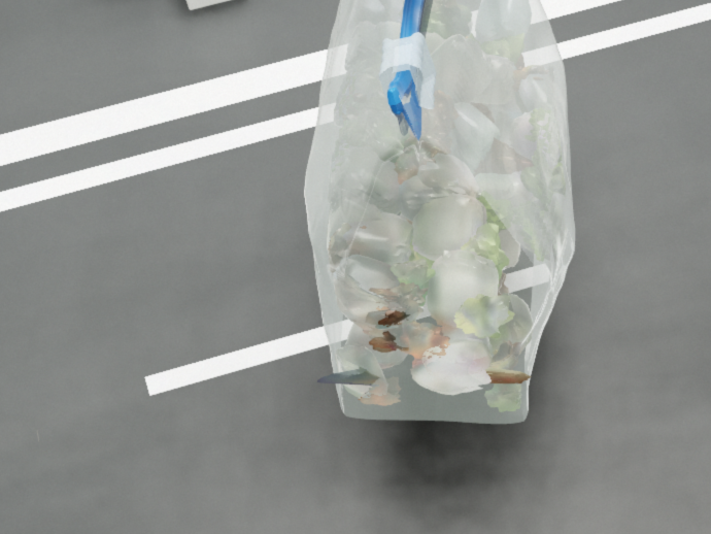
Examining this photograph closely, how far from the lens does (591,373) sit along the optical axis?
0.456m

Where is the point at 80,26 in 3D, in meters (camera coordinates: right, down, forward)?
(-0.126, -0.110, 0.617)

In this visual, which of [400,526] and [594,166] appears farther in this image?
[594,166]

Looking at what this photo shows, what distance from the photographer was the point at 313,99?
567mm

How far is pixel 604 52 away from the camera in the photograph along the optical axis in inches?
22.50

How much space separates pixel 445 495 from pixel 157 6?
0.299 m

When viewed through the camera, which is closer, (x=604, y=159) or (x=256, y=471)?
(x=256, y=471)

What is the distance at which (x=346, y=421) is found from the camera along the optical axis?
451 mm

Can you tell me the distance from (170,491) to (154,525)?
0.013m

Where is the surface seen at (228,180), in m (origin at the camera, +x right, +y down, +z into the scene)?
(-0.051, -0.034, 0.537)

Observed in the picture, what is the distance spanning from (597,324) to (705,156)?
0.096 meters

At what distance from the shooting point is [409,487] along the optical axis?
1.412 feet

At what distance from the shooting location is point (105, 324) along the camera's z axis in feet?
1.607

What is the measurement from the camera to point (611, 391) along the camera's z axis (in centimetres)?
45.0

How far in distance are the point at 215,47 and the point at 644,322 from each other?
23.6 centimetres

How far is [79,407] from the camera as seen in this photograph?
464mm
